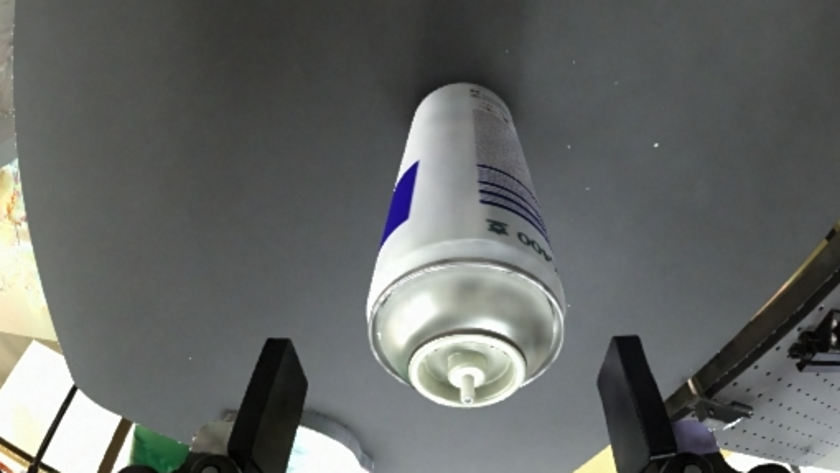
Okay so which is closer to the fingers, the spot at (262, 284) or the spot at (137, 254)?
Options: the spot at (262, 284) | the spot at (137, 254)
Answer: the spot at (262, 284)
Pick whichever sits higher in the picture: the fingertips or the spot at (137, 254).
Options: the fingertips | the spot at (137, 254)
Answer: the spot at (137, 254)
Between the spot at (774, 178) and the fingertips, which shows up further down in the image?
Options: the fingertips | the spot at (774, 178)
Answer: the fingertips
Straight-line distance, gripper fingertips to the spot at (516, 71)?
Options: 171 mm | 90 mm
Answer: 171 mm
